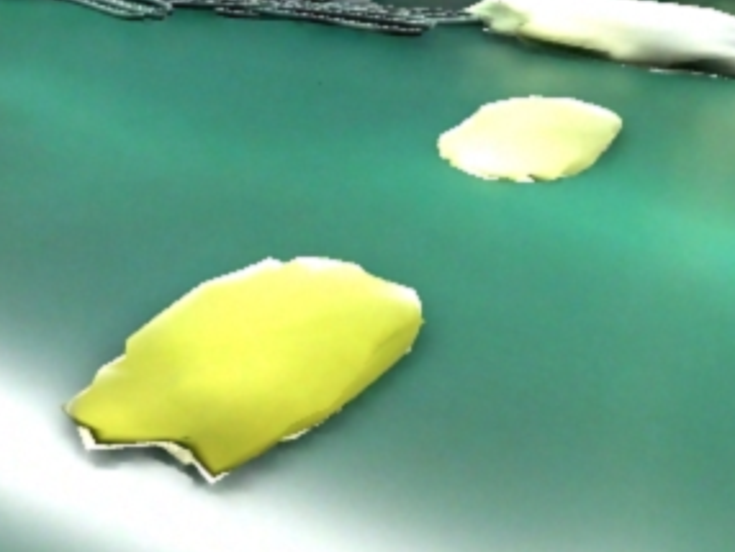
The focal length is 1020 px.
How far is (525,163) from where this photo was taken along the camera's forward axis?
1.070 ft

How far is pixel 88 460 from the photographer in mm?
176

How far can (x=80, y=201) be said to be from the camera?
0.278m

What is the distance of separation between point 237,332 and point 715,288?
124 mm

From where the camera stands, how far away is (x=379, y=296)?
230 mm

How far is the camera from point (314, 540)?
164mm

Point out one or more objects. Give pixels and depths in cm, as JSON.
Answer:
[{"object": "flat yellow scrap", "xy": [330, 335], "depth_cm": 21.2}]

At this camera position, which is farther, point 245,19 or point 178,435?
point 245,19

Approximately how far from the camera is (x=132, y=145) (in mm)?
322

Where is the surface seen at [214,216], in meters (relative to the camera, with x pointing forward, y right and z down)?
(0.276, -0.042, -0.016)

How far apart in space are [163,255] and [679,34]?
11.26 inches

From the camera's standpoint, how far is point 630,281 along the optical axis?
26.1 cm

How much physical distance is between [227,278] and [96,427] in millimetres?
57

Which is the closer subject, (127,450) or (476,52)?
(127,450)

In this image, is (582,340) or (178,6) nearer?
(582,340)

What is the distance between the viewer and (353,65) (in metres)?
0.426

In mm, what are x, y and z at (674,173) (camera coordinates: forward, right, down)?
(335, 96, -32)
